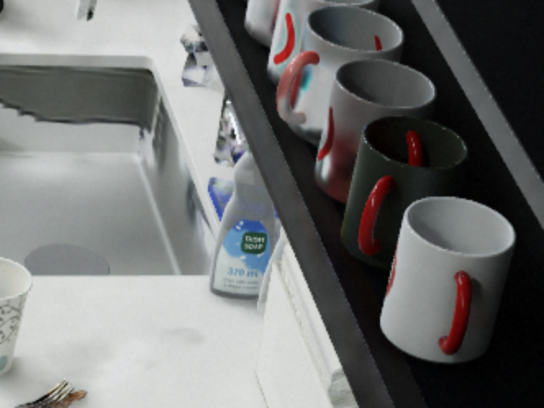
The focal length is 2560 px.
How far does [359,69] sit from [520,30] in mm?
357

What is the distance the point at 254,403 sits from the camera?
2.91m

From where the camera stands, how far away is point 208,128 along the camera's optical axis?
135.97 inches

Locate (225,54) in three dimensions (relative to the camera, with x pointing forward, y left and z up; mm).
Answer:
(2264, 41, 132)

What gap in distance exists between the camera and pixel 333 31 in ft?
6.96

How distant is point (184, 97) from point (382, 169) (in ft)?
5.36

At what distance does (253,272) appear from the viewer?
3071mm

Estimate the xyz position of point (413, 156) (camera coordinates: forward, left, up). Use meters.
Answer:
(1.962, -0.109, 0.036)

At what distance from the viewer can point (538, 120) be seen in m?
1.58

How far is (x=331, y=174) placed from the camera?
2.01 metres

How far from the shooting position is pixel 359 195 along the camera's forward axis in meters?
1.93

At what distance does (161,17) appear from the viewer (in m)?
3.72
